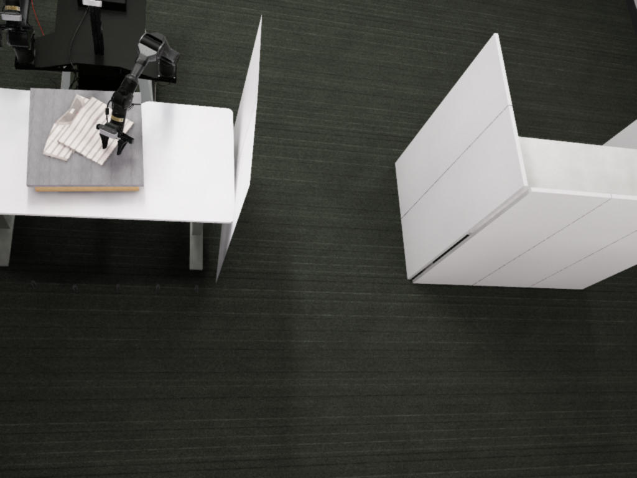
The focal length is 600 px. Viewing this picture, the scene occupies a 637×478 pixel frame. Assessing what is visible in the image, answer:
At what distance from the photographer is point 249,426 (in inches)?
122.36

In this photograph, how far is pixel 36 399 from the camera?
2901 mm

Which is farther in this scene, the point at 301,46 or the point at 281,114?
the point at 301,46

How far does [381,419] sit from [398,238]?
109.9 cm

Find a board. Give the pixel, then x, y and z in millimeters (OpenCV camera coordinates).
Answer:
[45,108], at (-1164, -555, 2569)

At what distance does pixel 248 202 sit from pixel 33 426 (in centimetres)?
161.7

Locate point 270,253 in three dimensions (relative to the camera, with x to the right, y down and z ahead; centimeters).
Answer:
(-27.9, 8.5, 349.3)

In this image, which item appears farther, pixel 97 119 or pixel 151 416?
pixel 151 416

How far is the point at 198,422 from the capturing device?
305.0cm

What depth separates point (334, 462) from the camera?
123.98 inches

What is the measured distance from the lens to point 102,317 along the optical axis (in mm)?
3120

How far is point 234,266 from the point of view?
3407 mm

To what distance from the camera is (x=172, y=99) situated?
145.92 inches

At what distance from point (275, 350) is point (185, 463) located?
28.72 inches

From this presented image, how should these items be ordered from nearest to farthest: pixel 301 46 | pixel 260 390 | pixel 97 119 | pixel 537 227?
pixel 97 119 < pixel 537 227 < pixel 260 390 < pixel 301 46

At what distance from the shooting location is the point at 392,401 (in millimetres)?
3352

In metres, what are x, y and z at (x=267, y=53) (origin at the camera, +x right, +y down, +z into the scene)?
(-0.342, -1.233, 4.021)

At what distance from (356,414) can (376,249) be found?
98.5 cm
